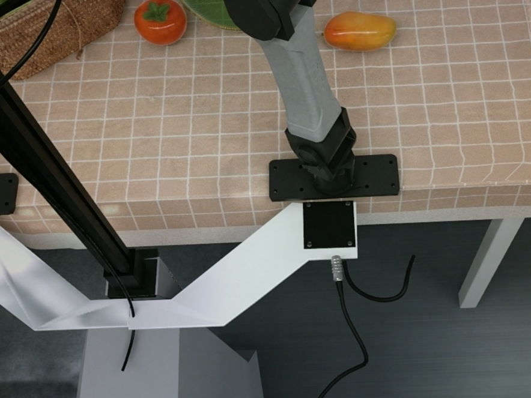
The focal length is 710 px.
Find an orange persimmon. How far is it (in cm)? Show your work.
Pixel: (160, 24)
Opposite edges: (134, 22), (186, 22)
Size in the image = 186 - 134 = 52 px
Actual size ≈ 8.6 cm
Distance = focal length · actual size / size in the image = 710 · 8.6 / 52 = 117.4 cm
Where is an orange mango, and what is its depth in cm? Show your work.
Pixel: (362, 30)
Opposite edges: (325, 27), (393, 37)
Size in the image = √((393 - 325)² + (37 - 27)²) = 69 px
Actual size ≈ 11.4 cm
Distance = focal length · actual size / size in the image = 710 · 11.4 / 69 = 117.3 cm
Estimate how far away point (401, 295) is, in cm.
96.5
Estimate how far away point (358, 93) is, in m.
1.163
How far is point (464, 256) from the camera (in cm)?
184.0
